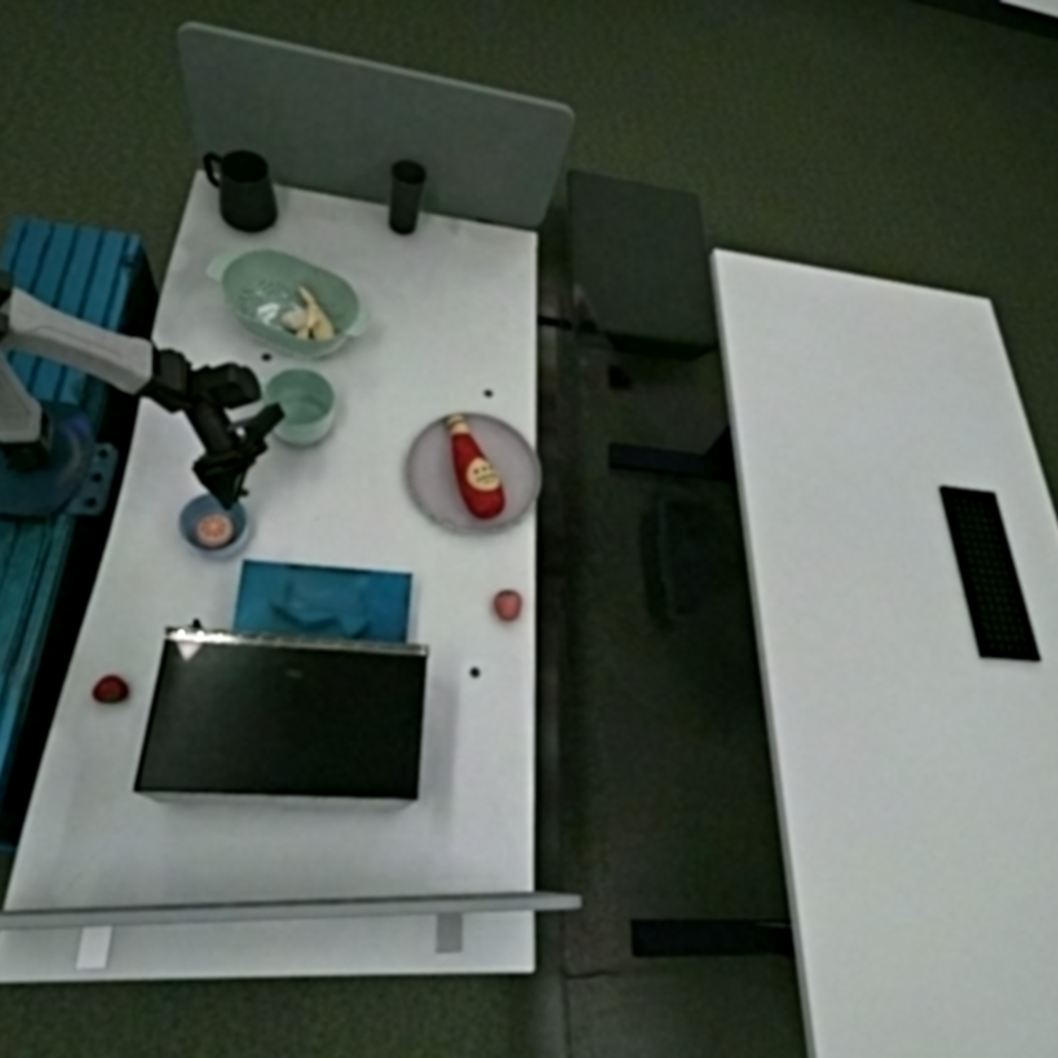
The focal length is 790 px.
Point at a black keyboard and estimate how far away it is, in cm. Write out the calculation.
Pixel: (982, 544)
Endpoints: (967, 487), (1010, 659)
Apparent span = √((1010 - 967)² + (659 - 487)²) = 177 px
Real span ≈ 35.4 cm
Distance = focal length × real span / apparent span = 790 × 35.4 / 177 = 158.0 cm
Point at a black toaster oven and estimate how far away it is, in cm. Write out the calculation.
Pixel: (312, 683)
Endpoints: (155, 677), (425, 697)
Apparent span = √((425 - 155)² + (697 - 677)²) = 271 px
Real span ≈ 36.9 cm
Distance = focal length × real span / apparent span = 790 × 36.9 / 271 = 107.6 cm
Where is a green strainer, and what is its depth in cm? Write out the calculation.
Pixel: (250, 266)
Endpoints: (207, 268), (362, 333)
Apparent span = √((362 - 207)² + (333 - 268)²) = 168 px
Real span ≈ 31.1 cm
Distance = focal length × real span / apparent span = 790 × 31.1 / 168 = 146.2 cm
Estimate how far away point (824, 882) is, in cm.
123.3
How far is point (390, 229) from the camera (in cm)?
175.7
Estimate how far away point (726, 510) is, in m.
2.37
